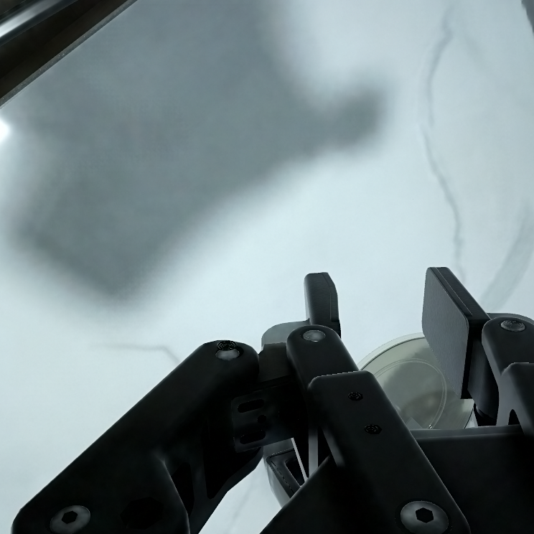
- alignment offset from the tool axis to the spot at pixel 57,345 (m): left: 0.14 and down: 0.07
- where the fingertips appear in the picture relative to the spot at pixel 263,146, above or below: below
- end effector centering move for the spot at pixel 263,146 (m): left: 0.03 and up: 0.02
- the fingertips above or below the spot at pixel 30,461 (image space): above
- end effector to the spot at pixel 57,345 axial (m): 0.11
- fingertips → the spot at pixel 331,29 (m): 0.18
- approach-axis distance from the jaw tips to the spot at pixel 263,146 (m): 0.15
